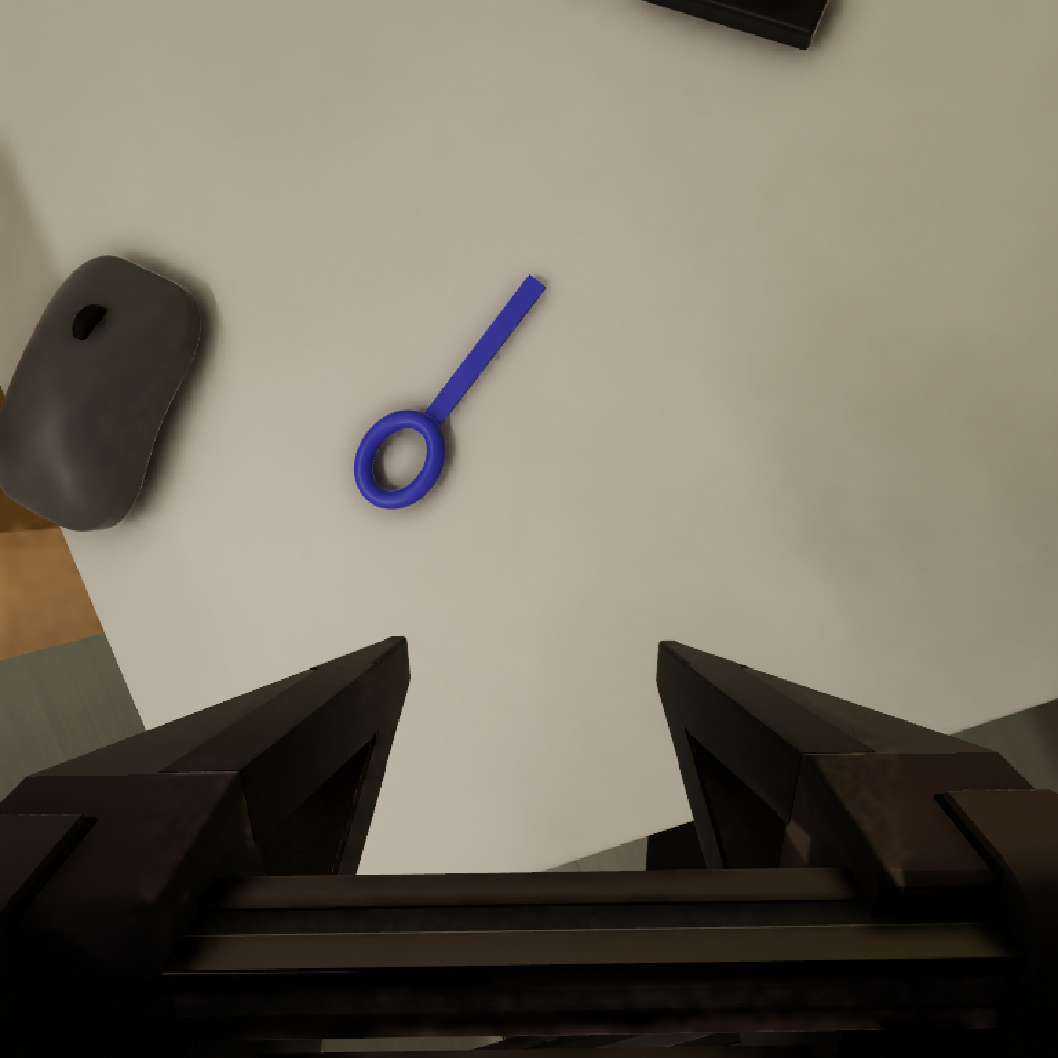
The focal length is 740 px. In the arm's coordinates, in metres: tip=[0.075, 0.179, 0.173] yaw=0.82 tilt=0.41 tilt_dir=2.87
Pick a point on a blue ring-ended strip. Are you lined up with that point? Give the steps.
Blue ring-ended strip: at (415, 418)
Going straight down, the gripper lands at: (594, 575)
Offset right in the image ~ -0.071 m
Offset up in the image ~ 0.064 m
Image right, in the arm's axes = (cos(yaw), sin(yaw)) = (cos(0.82), sin(0.82)) = (0.682, 0.731)
Image up, in the arm's axes = (-sin(yaw), cos(yaw)) = (-0.731, 0.682)
Move = offset right * image right + offset up * image up = -0.071 * (0.682, 0.731) + 0.064 * (-0.731, 0.682) = (-0.095, -0.008) m
Target = tip + move = (0.075, 0.179) + (-0.095, -0.008) = (-0.020, 0.171) m
Length of the move = sqrt((-0.095)**2 + (-0.008)**2) = 0.095 m
Lined up (within 0.02 m)? 0.095 >= 0.02, so no
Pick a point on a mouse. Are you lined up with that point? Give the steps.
Mouse: at (84, 338)
Going straight down, the gripper lands at: (594, 575)
Offset right in the image ~ -0.200 m
Offset up in the image ~ 0.098 m
Image right, in the arm's axes = (cos(yaw), sin(yaw)) = (cos(0.82), sin(0.82)) = (0.682, 0.731)
Image up, in the arm's axes = (-sin(yaw), cos(yaw)) = (-0.731, 0.682)
Move = offset right * image right + offset up * image up = -0.200 * (0.682, 0.731) + 0.098 * (-0.731, 0.682) = (-0.208, -0.079) m
Target = tip + move = (0.075, 0.179) + (-0.208, -0.079) = (-0.133, 0.100) m
Length of the move = sqrt((-0.208)**2 + (-0.079)**2) = 0.222 m
Lined up (within 0.02 m)? 0.222 >= 0.02, so no
